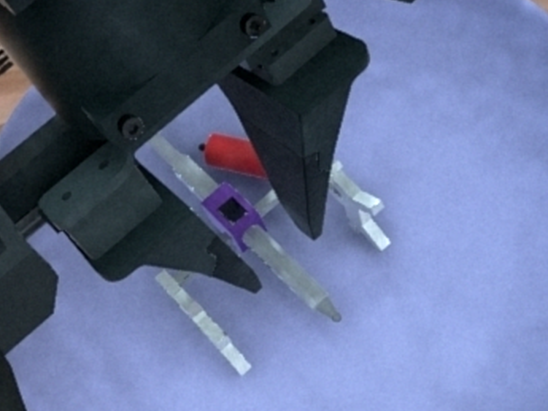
As the crow flies, the spindle located at (229, 205) to the spot at (307, 94) is 0.092m.
The spot at (170, 348) sits 0.305m from the camera.
From the lens, the spindle located at (229, 205) is about 0.300m away.
From the camera, the spot at (486, 361) is more distant than the spot at (318, 56) by 0.058m.
The depth of the spot at (307, 94) is 0.217m.
